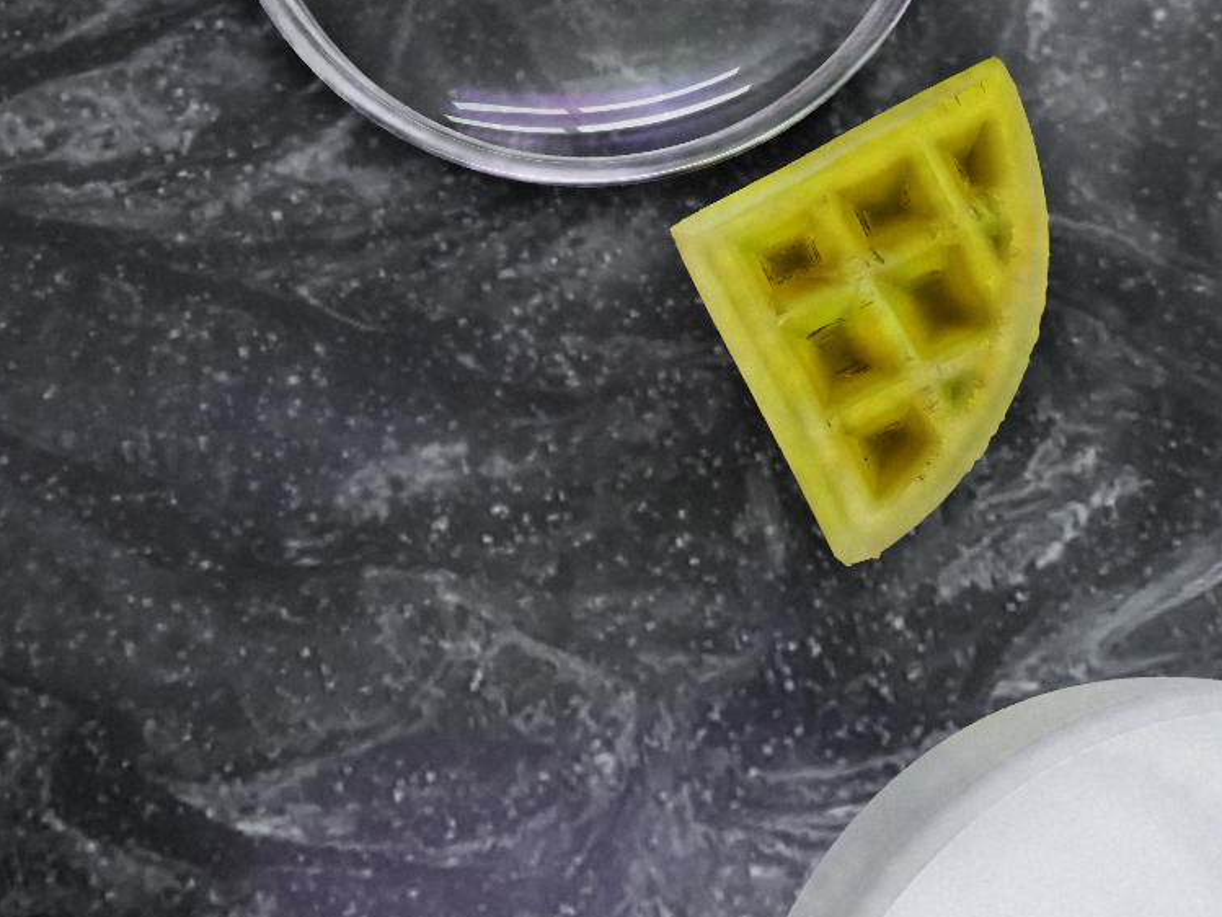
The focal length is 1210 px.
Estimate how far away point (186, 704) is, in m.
0.28
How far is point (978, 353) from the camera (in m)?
0.25
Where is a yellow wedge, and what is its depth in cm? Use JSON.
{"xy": [938, 227], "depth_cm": 24.7}
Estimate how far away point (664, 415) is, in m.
0.28
